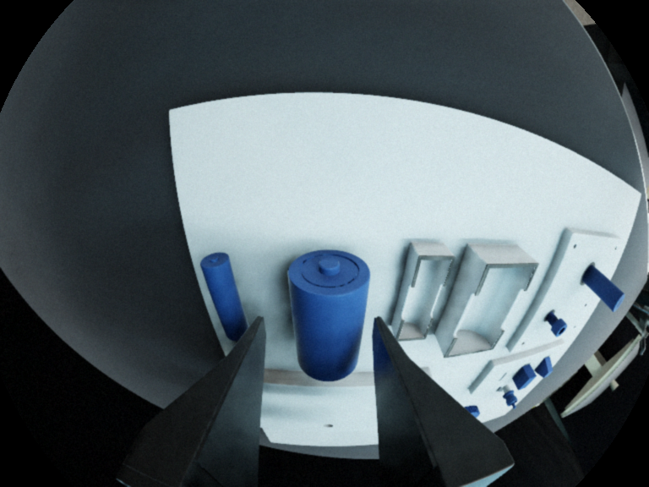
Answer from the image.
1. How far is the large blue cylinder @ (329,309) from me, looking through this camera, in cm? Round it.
8 centimetres
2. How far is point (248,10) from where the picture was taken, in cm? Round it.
6 centimetres
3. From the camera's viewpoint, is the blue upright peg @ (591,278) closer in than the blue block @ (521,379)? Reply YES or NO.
YES
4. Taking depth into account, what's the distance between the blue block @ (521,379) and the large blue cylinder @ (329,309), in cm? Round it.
23 centimetres
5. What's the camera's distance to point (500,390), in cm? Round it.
19 centimetres
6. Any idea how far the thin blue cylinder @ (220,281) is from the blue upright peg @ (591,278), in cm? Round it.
25 centimetres
